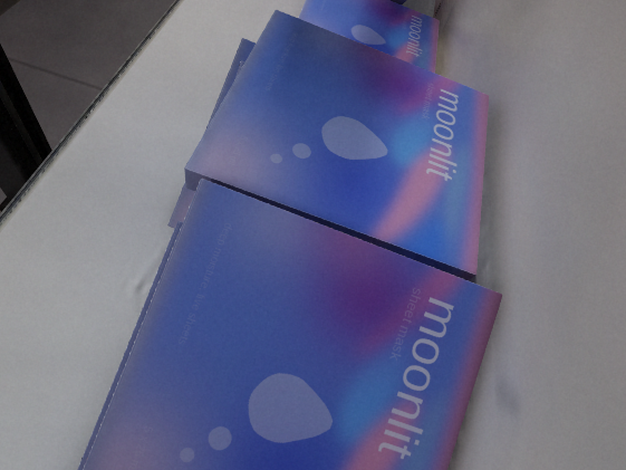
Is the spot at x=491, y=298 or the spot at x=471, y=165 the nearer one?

spot at x=491, y=298

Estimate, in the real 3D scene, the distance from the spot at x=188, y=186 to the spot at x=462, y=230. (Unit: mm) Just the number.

148

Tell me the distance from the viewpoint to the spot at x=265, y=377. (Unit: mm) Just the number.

183

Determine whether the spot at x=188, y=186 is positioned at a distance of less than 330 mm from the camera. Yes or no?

Yes.

